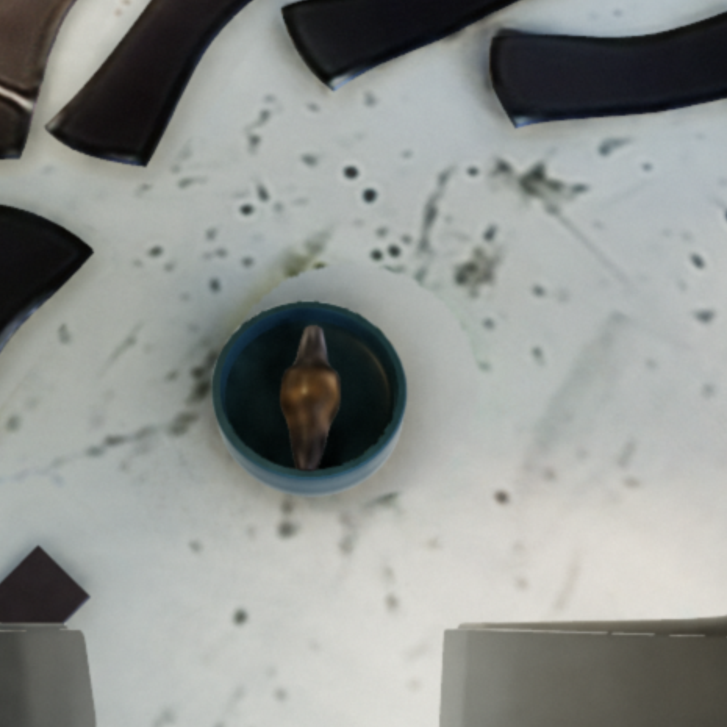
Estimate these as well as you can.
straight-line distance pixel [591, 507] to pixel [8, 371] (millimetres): 100
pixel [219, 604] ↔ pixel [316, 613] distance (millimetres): 15
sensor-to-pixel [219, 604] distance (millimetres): 169
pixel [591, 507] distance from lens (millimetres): 177
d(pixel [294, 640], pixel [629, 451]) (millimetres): 63
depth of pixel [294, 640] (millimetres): 168
